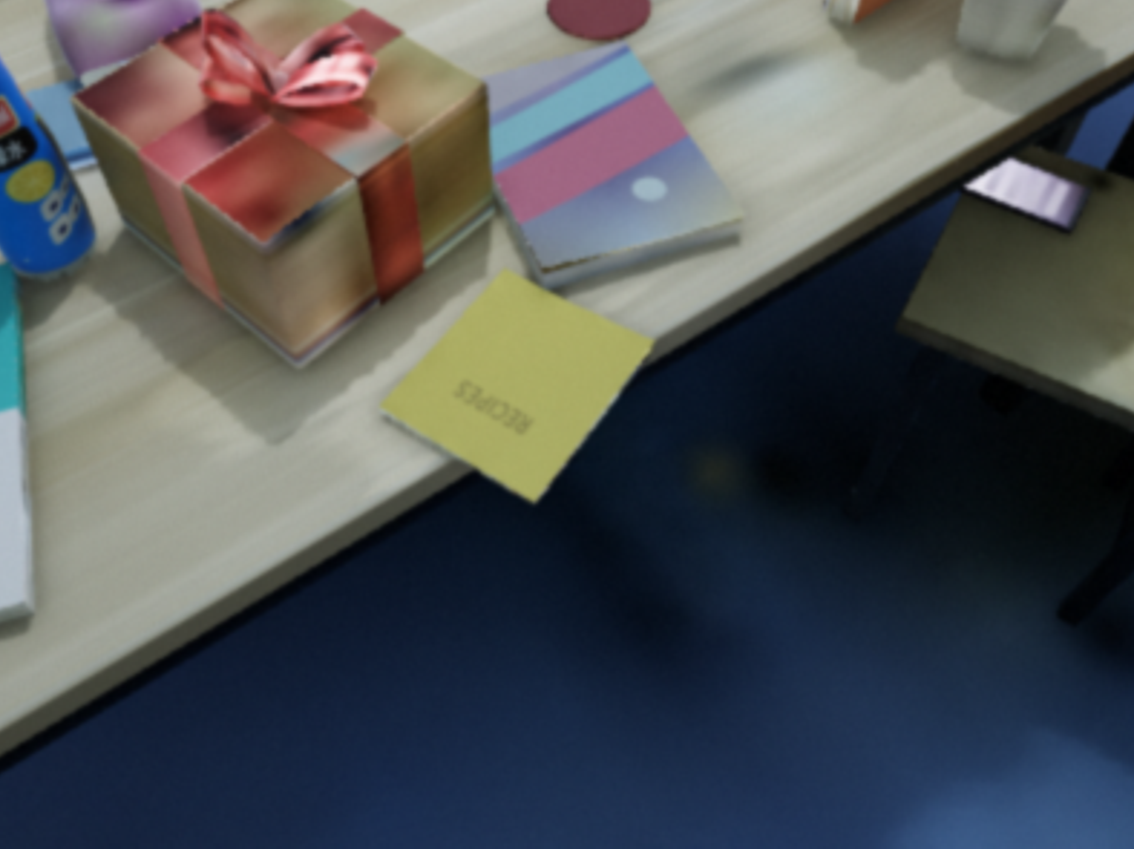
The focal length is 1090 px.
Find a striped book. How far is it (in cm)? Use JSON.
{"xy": [588, 197], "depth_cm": 77.9}
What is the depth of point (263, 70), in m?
0.69
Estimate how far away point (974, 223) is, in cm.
117.1
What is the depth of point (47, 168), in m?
0.71
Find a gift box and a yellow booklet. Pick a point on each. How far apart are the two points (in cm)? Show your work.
Gift box: pixel (292, 125), depth: about 68.4 cm
Yellow booklet: pixel (533, 369), depth: about 70.5 cm
Offset in the image plane: about 21.7 cm
Depth offset = 70.5 - 68.4 = 2.1 cm
Total distance = sqrt(offset in the image plane^2 + depth offset^2) = sqrt(21.7^2 + 2.1^2) = 21.8 cm
